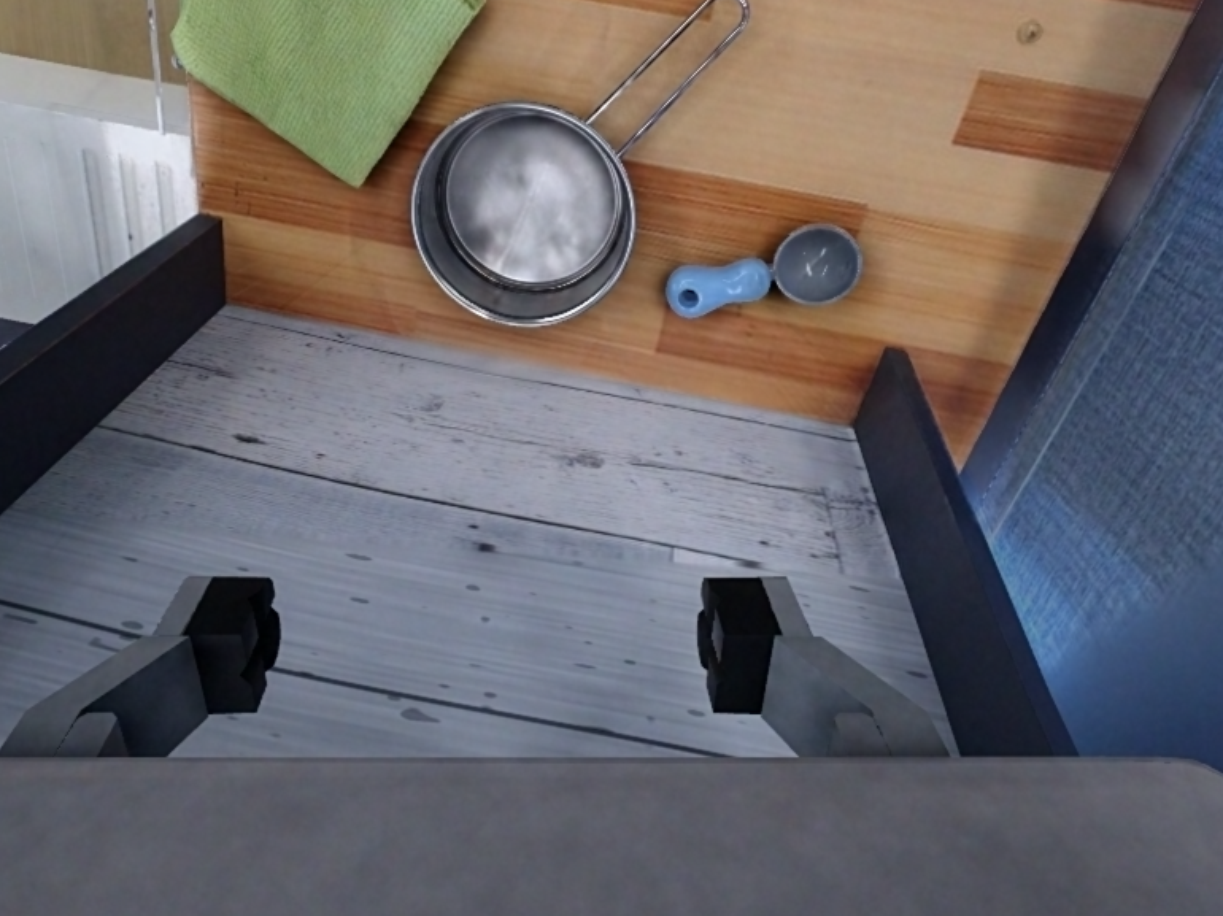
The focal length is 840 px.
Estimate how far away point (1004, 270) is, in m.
0.369
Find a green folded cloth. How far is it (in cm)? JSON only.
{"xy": [324, 45], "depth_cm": 35.4}
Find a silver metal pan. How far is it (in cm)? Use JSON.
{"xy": [502, 218], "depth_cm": 38.8}
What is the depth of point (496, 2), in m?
0.344
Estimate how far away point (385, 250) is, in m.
0.407
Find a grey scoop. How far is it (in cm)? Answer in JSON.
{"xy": [815, 261], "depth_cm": 37.6}
